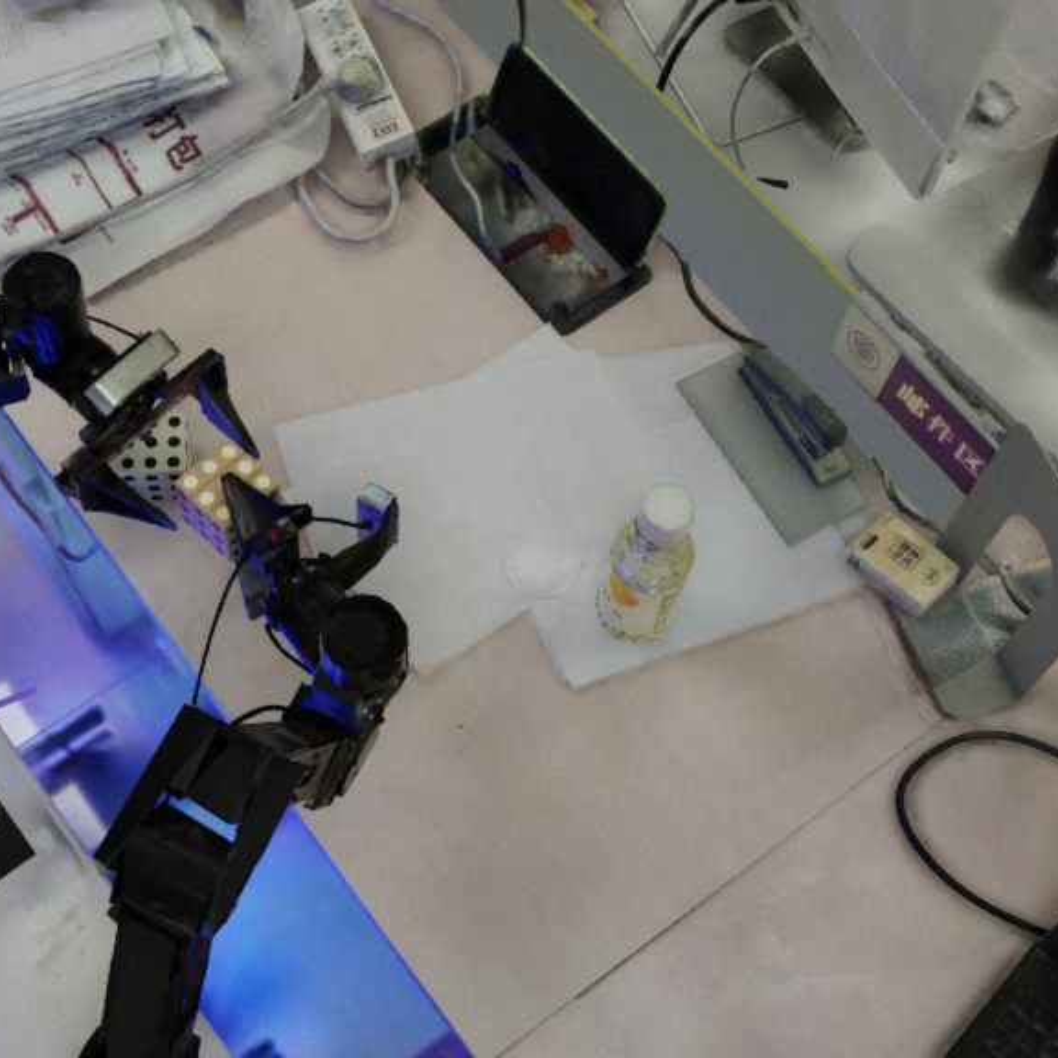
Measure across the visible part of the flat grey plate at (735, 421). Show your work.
Actual size ≈ 18.1 cm
Opposite edges: (714, 364), (828, 526)
Size in the image = √((828 − 714)² + (526 − 364)²) = 198 px
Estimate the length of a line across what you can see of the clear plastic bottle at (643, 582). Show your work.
Actual size ≈ 6.1 cm
Opposite edges: (606, 571), (681, 594)
Size in the image = √((681 − 606)² + (594 − 571)²) = 78 px
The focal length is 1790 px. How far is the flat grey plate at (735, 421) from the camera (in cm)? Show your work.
Depth = focal length × actual size / size in the image = 1790 × 18.1 / 198 = 163.6 cm
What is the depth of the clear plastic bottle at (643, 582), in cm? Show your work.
Depth = focal length × actual size / size in the image = 1790 × 6.1 / 78 = 140.0 cm
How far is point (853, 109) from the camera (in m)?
1.559
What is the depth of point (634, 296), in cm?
164.8
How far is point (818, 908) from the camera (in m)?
1.401
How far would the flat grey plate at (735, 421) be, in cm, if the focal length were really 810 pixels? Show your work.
Depth = focal length × actual size / size in the image = 810 × 18.1 / 198 = 74.0 cm
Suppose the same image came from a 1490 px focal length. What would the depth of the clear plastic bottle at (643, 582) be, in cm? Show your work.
Depth = focal length × actual size / size in the image = 1490 × 6.1 / 78 = 116.5 cm
